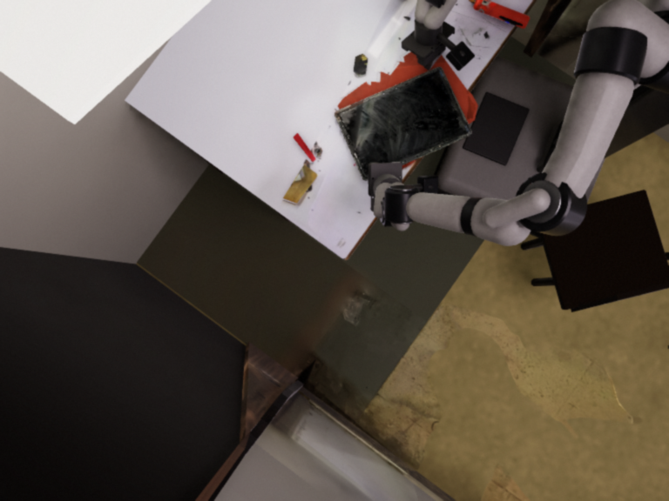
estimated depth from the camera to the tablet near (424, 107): 1.3m
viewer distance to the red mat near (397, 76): 1.4m
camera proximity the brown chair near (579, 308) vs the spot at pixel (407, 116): the spot at pixel (407, 116)
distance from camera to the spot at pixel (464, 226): 1.0m
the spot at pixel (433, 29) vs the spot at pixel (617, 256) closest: the spot at pixel (433, 29)
